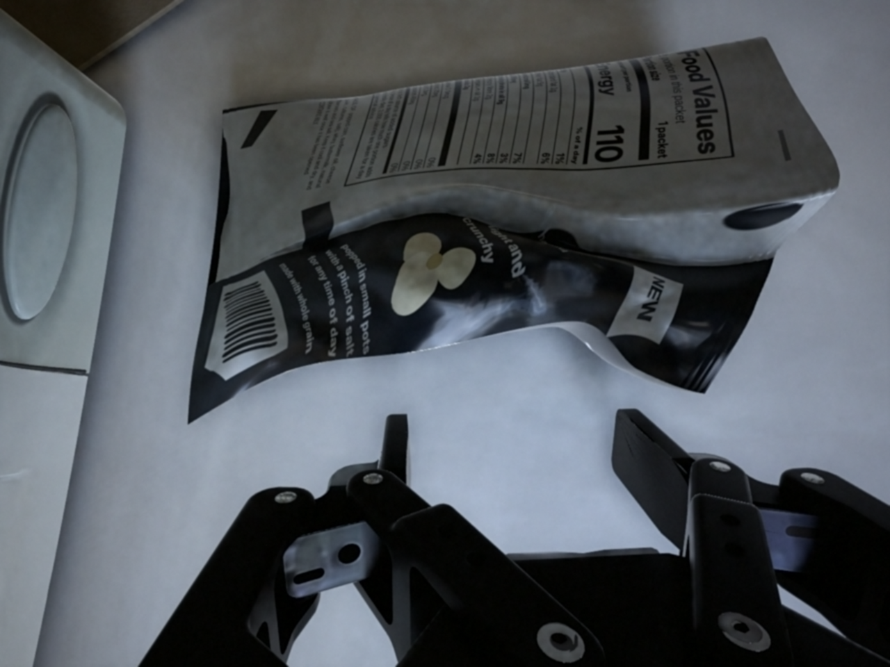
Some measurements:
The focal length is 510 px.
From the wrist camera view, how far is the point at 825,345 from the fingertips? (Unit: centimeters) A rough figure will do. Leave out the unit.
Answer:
12
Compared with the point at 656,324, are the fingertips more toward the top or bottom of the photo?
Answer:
bottom
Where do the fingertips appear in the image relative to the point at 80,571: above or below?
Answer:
above
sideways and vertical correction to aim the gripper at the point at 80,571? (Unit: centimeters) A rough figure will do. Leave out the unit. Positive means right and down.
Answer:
-15, 6
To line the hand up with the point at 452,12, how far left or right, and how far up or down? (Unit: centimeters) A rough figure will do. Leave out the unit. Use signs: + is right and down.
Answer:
-1, -15
